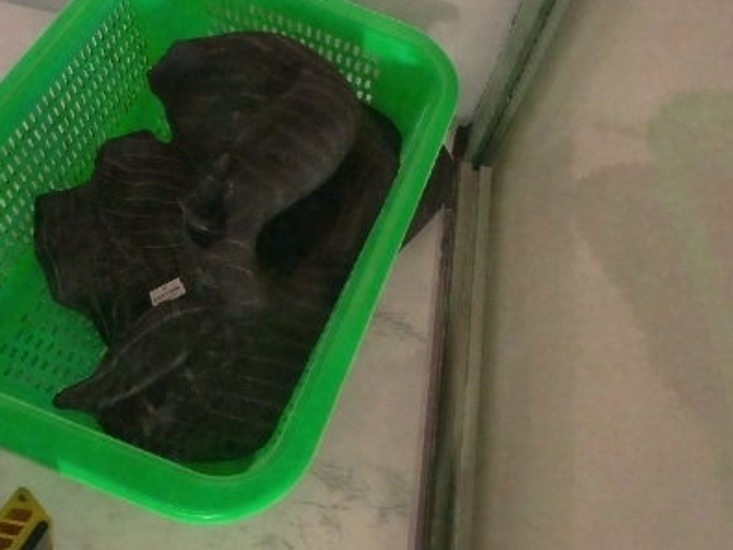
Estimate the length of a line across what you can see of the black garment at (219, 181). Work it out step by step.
Actual size ≈ 27.2 cm
Endpoints: (101, 427), (289, 37)
Size in the image = √((289 - 101)² + (427 - 37)²) = 433 px
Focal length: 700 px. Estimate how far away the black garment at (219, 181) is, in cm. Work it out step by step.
Depth = focal length × actual size / size in the image = 700 × 27.2 / 433 = 44.0 cm
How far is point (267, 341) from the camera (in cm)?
41.2
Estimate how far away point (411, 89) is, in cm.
52.0
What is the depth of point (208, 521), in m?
0.34
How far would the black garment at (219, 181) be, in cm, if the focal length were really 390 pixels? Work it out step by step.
Depth = focal length × actual size / size in the image = 390 × 27.2 / 433 = 24.5 cm
